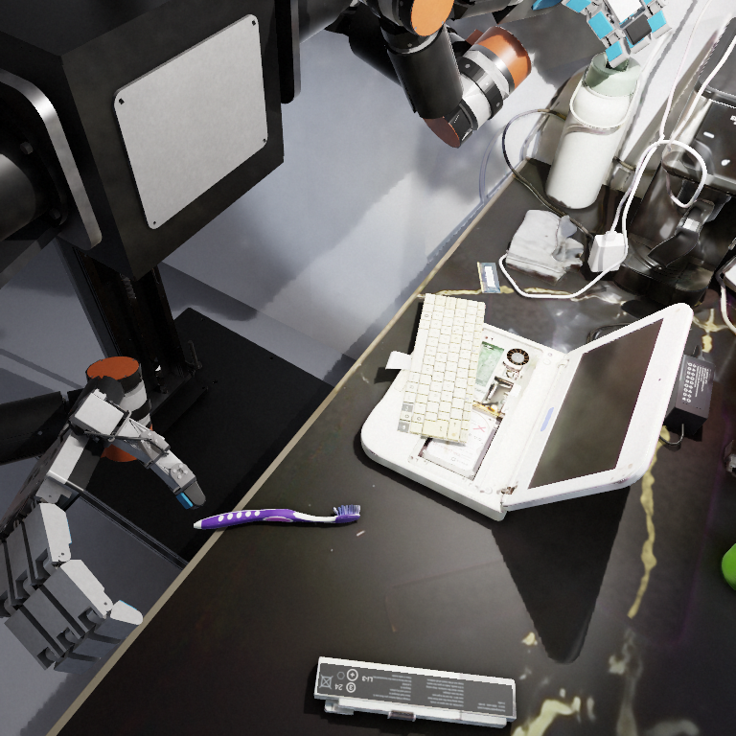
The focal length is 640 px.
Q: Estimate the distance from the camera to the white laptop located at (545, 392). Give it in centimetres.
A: 86.2cm
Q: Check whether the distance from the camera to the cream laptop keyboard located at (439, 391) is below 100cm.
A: yes
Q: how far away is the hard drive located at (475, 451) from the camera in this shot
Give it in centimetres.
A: 81.0cm
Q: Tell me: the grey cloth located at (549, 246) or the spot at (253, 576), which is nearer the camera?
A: the spot at (253, 576)
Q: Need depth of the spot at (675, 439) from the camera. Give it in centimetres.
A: 85.8cm
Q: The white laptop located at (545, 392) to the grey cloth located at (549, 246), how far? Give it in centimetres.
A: 30.9cm
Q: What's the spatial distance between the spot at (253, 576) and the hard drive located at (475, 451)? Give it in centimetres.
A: 30.9cm
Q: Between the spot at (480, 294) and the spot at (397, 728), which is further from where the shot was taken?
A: the spot at (480, 294)
